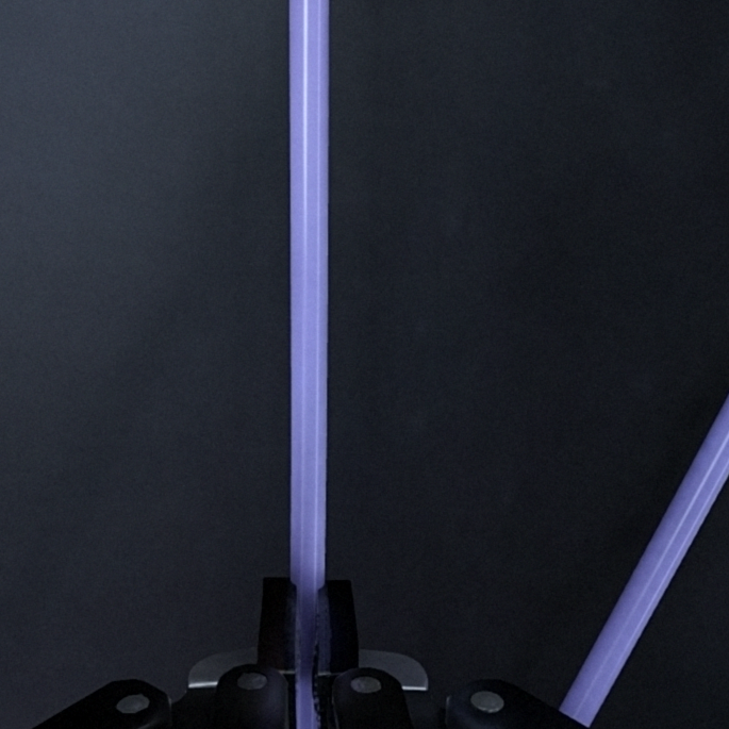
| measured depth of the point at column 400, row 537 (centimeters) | 28.6 |
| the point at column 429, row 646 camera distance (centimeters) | 29.7 |
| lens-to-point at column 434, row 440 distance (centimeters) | 27.8 |
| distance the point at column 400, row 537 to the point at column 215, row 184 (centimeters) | 11.6 |
